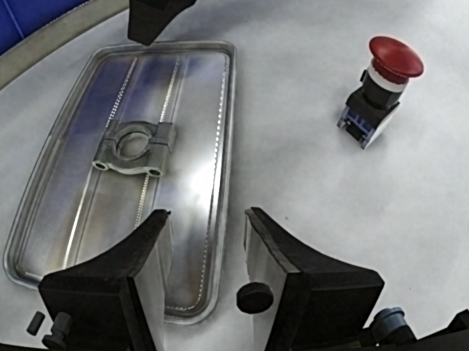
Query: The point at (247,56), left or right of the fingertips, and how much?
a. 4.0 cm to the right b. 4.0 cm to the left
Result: a. 4.0 cm to the right
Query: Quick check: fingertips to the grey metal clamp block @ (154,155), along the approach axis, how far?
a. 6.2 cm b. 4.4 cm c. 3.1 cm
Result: a. 6.2 cm
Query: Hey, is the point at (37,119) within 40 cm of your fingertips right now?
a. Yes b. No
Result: a. Yes
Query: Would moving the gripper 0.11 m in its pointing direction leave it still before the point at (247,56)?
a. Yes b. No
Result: a. Yes
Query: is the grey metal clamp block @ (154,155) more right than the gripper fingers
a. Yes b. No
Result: b. No
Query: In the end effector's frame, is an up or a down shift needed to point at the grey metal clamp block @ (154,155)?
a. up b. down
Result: a. up
